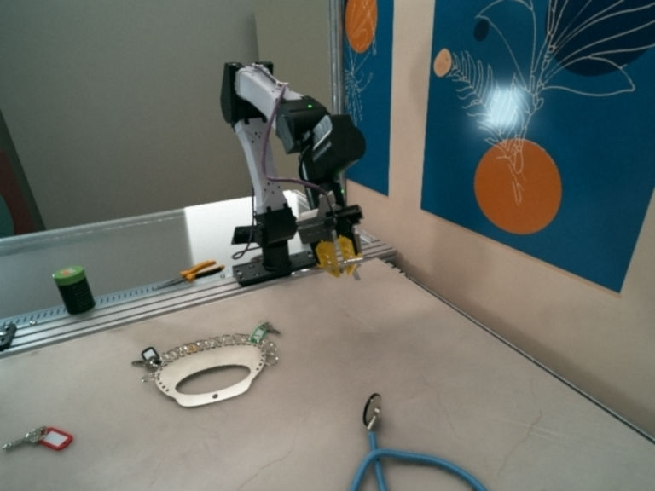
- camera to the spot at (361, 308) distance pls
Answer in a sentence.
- Seen from the camera, the spot at (361, 308) lies at a depth of 0.724m.
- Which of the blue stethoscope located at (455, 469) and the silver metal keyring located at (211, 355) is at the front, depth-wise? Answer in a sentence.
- Of the blue stethoscope located at (455, 469) and the silver metal keyring located at (211, 355), the shallower in depth is the blue stethoscope.
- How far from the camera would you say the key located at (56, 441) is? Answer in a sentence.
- The key located at (56, 441) has a depth from the camera of 0.471m.
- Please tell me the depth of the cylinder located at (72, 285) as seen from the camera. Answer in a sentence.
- The camera sees the cylinder located at (72, 285) at a depth of 0.703m.
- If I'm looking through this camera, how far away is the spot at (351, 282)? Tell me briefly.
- From the lens, the spot at (351, 282) is about 0.816m away.
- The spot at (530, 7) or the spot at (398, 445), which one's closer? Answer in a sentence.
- The spot at (398, 445) and the spot at (530, 7) differ in depth, and the closer of them is the spot at (398, 445).
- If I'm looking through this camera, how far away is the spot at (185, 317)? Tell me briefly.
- The spot at (185, 317) sits 0.717m from the camera.
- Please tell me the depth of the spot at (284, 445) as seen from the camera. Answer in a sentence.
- The distance between the lens and the spot at (284, 445) is 0.458m.
